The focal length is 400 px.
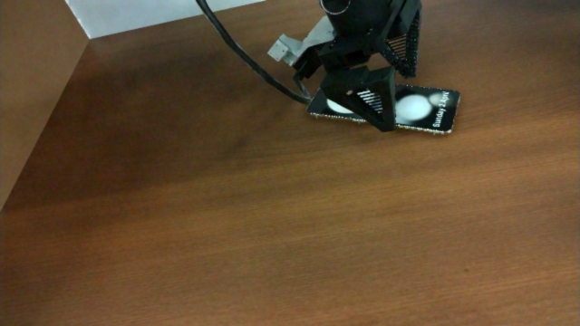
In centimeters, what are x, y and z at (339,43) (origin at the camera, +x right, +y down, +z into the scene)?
(4.6, -11.2, 36.8)

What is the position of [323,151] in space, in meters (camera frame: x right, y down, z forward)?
(0.036, -0.012, 0.430)

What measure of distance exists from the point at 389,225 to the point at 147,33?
0.590m

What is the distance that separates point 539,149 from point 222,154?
32.6 centimetres

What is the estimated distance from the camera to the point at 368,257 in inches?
13.16

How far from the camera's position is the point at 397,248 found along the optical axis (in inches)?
13.19

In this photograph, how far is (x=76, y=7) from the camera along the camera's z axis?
2.338 feet

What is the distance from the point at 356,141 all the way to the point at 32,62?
0.485 m

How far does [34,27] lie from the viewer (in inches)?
23.55

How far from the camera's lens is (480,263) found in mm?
312

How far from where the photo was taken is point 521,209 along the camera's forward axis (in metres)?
0.338

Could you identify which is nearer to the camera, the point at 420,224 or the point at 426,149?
the point at 420,224

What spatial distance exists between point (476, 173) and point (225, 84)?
1.137 feet

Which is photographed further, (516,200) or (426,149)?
(426,149)

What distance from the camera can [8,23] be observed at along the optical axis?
544 millimetres

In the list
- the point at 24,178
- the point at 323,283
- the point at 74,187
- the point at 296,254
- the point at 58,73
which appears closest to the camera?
the point at 323,283

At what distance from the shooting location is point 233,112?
509mm

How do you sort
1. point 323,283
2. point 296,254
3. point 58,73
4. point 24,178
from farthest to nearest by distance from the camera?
point 58,73 → point 24,178 → point 296,254 → point 323,283

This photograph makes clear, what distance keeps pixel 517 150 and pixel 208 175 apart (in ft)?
1.037

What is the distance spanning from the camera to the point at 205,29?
69.0 centimetres

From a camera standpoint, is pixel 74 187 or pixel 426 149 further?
pixel 74 187

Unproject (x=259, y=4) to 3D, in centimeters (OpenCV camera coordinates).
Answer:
(-5.5, -28.9, 71.8)

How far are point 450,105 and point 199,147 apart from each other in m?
0.290
